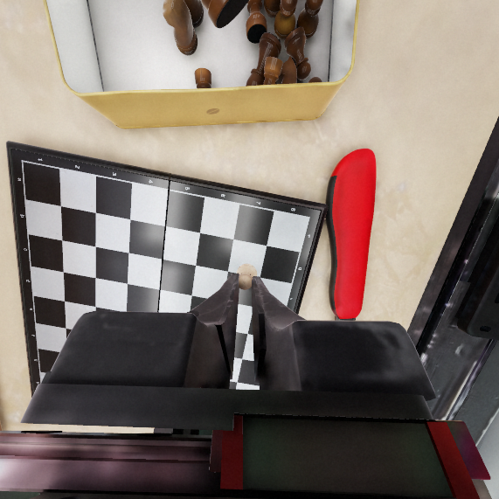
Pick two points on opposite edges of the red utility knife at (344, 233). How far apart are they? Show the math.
Actual size ≈ 3.9 cm
Opposite edges: (327, 233), (370, 235)
Size in the image = √((370 − 327)² + (235 − 233)²) = 43 px
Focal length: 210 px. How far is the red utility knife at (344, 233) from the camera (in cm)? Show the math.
Depth = focal length × actual size ÷ size in the image = 210 × 3.9 ÷ 43 = 19.0 cm
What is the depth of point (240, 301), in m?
0.211
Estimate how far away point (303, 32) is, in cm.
15.5
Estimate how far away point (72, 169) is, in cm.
18.2
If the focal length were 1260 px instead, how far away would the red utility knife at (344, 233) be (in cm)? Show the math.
Depth = focal length × actual size ÷ size in the image = 1260 × 3.9 ÷ 43 = 114.3 cm
